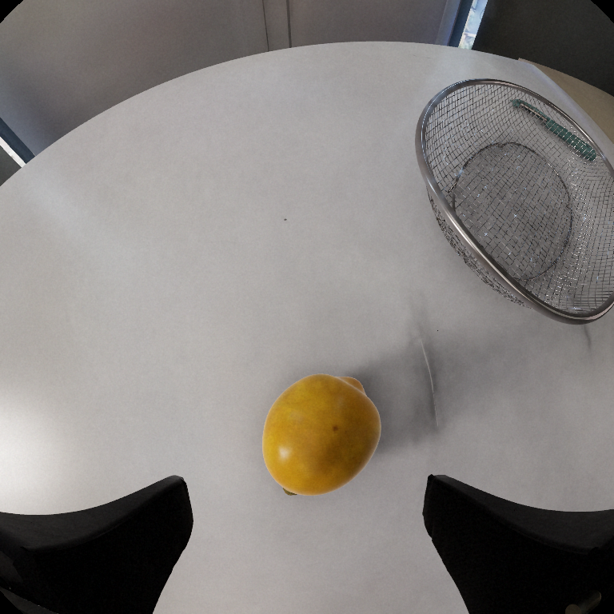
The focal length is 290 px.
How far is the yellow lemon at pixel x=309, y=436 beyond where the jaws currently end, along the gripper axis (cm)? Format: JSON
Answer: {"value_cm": 3.0}
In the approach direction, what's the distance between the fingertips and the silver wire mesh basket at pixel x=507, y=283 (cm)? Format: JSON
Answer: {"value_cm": 3.4}
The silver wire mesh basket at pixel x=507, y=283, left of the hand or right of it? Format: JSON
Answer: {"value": "right"}
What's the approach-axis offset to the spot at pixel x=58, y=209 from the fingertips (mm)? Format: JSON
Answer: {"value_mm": 140}
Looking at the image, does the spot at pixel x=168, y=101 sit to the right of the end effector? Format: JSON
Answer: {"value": false}
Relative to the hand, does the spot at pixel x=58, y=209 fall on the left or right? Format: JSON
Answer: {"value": "left"}
